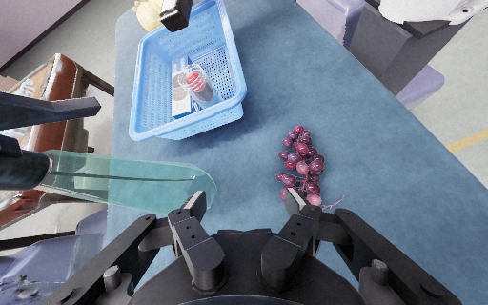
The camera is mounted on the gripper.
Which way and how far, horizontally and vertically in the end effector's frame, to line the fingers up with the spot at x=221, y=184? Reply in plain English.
Shift 2.0 inches left and 1.8 inches down.
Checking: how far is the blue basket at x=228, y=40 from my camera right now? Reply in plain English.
Approximately 11.8 inches.
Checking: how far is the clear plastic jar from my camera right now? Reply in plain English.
Approximately 11.1 inches.
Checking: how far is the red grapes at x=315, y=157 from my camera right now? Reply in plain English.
Approximately 9.8 inches.
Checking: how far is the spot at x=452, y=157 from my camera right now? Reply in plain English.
Approximately 8.6 inches.
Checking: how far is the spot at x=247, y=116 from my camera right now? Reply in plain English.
Approximately 13.8 inches.
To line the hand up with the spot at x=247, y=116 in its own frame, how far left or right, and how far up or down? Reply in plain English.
It's 0.2 inches right and 4.0 inches up in the gripper's frame.
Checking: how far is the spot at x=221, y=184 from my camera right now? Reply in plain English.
Approximately 12.5 inches.
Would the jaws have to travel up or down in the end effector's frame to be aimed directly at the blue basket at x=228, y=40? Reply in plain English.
It's up in the gripper's frame.
